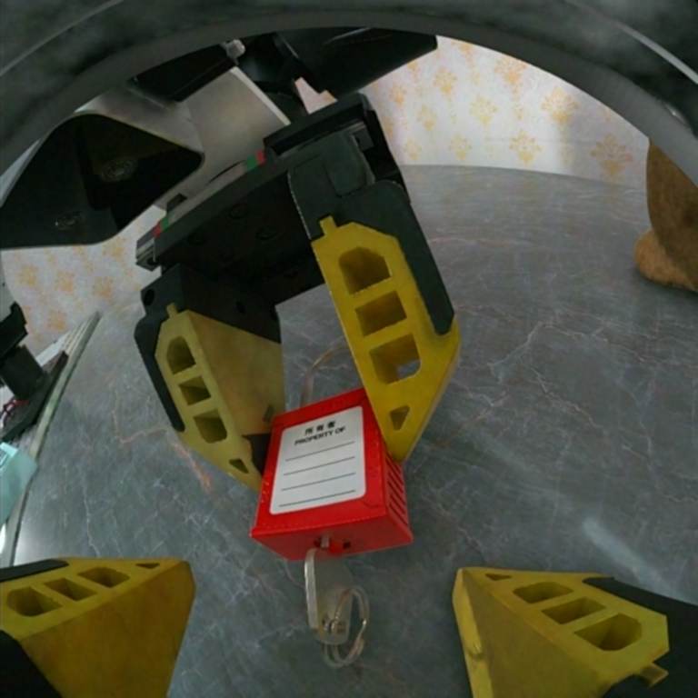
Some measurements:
From the camera, how far is the silver key near (x=332, y=585)? I need it in centimeters.
6.6
Find the distance between the red padlock near (x=310, y=486) and the camera. I need it in centimeters.
8.2
So how far away from us is the point at (x=496, y=452) in this picture? I need it in centimeters.
12.0
How far is the point at (x=112, y=481) beyond the point at (x=148, y=554) as seen from the camera? I need it in centimeters.
4.8
how far is it the silver key near (x=332, y=585) to the red padlock near (x=310, y=486)
I need it in centimeters.
2.6
